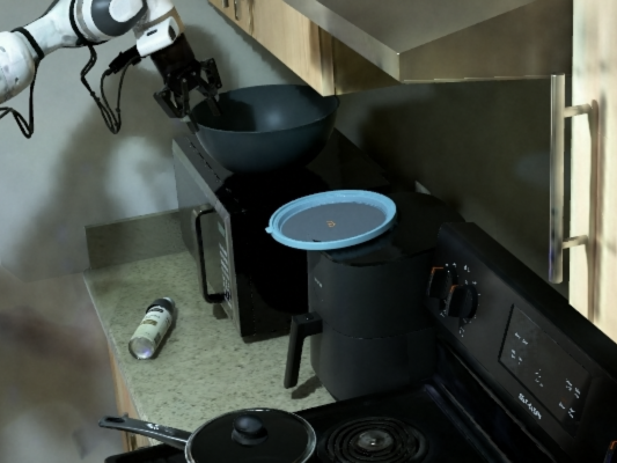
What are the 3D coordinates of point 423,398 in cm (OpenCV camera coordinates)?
(19.1, 27.9, 212.1)

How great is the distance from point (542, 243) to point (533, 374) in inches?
10.76

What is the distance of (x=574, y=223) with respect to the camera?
1201mm

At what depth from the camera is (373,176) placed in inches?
96.69

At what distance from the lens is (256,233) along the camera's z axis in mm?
2359

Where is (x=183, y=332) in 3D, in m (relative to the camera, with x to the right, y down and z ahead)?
(-0.247, 0.200, 2.514)

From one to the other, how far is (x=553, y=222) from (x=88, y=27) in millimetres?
1261

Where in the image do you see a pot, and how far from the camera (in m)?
[169, 439], 1.885 m

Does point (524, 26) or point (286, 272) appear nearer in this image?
point (524, 26)

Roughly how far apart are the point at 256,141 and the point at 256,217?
140mm

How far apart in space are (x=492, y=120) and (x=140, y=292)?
3.151 ft

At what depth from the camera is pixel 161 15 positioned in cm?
227.1

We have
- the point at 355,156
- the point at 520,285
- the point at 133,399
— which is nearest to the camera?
the point at 520,285

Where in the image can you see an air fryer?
(380, 362)

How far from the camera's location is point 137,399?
229.5 cm

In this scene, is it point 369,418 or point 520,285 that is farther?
point 369,418

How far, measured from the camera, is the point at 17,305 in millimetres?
2816

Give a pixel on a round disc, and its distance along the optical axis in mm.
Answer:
(351, 210), 2264 mm

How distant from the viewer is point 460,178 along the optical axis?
2.246m

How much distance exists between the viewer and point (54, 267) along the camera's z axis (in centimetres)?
281.2
